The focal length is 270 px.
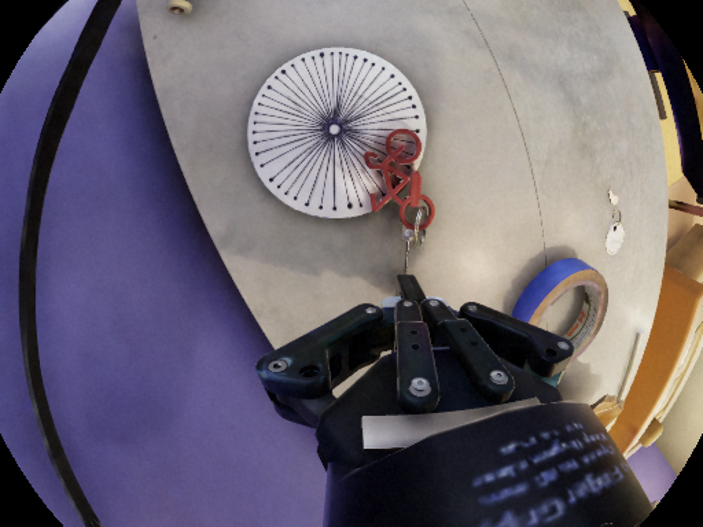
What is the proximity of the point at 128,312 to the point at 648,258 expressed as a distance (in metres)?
0.449

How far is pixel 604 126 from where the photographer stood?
0.128m

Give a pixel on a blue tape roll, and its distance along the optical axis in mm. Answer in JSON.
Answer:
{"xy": [543, 295], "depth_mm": 155}

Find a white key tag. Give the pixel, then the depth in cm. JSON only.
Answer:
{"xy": [615, 233], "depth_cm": 15.7}

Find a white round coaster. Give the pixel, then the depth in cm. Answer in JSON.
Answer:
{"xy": [305, 164], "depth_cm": 14.3}

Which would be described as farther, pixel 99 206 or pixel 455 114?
pixel 455 114

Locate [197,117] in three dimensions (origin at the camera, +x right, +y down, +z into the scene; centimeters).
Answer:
(-10.2, -9.6, 13.8)

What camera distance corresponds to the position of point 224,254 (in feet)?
0.561

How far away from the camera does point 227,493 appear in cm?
10.0

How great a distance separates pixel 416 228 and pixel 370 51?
0.112 metres

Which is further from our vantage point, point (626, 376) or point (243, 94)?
point (626, 376)

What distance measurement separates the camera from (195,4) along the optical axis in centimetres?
10.5

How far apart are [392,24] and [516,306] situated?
216 mm

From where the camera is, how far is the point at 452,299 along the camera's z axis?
181mm

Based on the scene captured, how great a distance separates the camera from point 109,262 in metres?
0.097

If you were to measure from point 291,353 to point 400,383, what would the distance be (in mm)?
39

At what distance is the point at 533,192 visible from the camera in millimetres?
153

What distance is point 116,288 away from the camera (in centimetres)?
9.7

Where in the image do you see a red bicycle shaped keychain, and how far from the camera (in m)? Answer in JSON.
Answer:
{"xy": [408, 201], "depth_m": 0.141}

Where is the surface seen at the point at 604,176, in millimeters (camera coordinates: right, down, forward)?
(209, -72, 143)

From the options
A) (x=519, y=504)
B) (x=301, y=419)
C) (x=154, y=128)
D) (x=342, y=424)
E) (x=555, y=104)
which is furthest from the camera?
(x=154, y=128)
